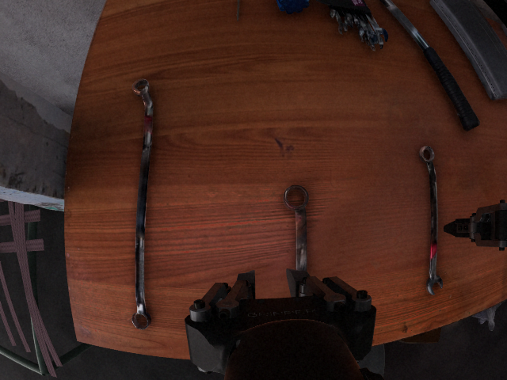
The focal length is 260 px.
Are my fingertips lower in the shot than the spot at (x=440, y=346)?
no
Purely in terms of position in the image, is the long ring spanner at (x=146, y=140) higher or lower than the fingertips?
higher
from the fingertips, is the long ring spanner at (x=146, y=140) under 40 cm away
yes
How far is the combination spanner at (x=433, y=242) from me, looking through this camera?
27.6 cm
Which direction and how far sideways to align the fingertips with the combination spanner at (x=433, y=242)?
21.7 cm to the right
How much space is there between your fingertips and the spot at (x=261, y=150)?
14.3 cm
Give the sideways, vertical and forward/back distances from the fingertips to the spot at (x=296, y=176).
3.4 cm to the right / 8.9 cm up / 7.2 cm forward
